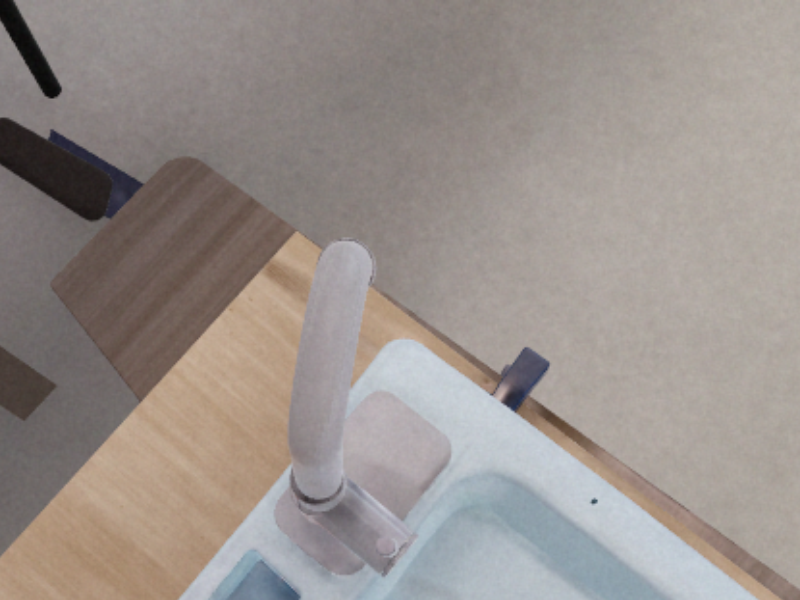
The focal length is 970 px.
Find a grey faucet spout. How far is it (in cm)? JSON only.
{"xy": [324, 323], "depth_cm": 33.0}
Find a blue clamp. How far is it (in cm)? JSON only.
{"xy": [506, 392], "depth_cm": 53.5}
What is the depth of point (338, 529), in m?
0.426
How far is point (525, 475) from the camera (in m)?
0.481
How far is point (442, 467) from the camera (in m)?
0.472
